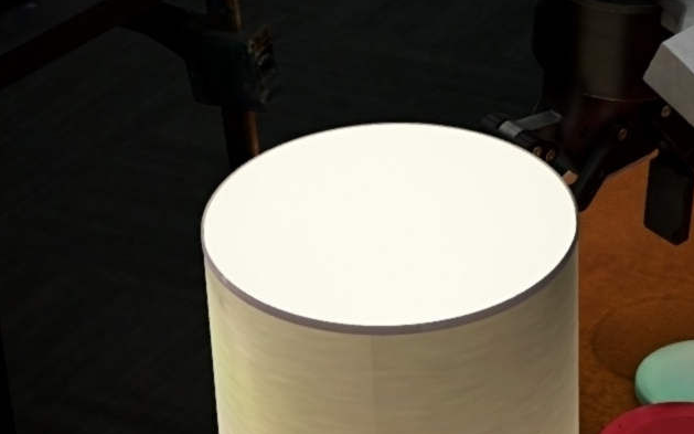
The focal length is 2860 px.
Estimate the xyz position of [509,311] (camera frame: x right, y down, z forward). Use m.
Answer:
(0.058, 0.034, 1.016)

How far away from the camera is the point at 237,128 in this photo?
5.026 feet

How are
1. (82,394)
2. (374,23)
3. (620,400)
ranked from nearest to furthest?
(620,400) < (82,394) < (374,23)

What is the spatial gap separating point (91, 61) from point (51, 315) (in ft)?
1.89

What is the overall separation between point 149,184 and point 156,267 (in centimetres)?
17.9

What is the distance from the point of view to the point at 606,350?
167.6 cm

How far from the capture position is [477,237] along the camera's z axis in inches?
44.78

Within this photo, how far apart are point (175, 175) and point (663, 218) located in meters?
1.69

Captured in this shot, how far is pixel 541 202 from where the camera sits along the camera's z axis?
1.10 meters

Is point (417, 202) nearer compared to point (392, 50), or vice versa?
point (417, 202)

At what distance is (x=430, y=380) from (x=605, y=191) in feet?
2.90

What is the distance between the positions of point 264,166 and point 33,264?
5.596 ft

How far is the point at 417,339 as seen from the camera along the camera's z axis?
100.6 centimetres

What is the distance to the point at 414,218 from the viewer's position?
3.748ft

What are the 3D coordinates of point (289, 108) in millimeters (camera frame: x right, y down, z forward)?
(-62, -116, 3065)

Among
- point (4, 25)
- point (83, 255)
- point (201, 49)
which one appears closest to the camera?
point (4, 25)

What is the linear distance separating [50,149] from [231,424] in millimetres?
1966

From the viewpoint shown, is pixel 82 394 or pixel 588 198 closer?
pixel 588 198

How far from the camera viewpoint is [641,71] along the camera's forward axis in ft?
3.82

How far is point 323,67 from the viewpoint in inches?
124.11

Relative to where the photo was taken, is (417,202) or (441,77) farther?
(441,77)

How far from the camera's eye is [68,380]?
2.59 metres

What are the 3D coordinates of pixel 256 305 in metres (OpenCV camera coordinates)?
(-0.032, 0.031, 1.020)
